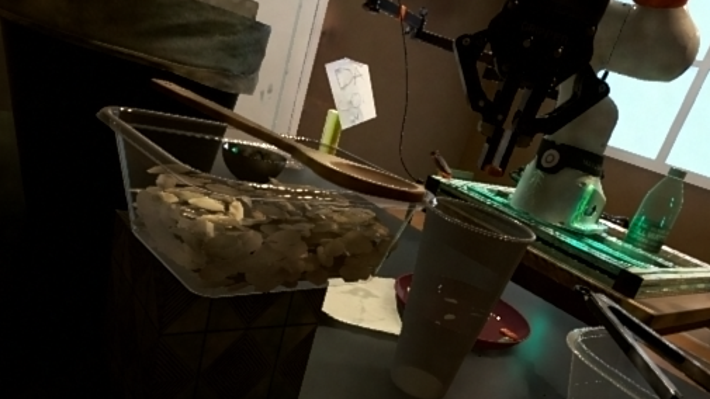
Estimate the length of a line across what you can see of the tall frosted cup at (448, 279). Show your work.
Actual size ≈ 18.5 cm
Endpoints: (391, 379), (489, 209)
Apparent size = √((489 − 391)² + (379 − 209)²) = 196 px
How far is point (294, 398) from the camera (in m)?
0.394
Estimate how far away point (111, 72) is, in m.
0.498
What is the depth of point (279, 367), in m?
0.370
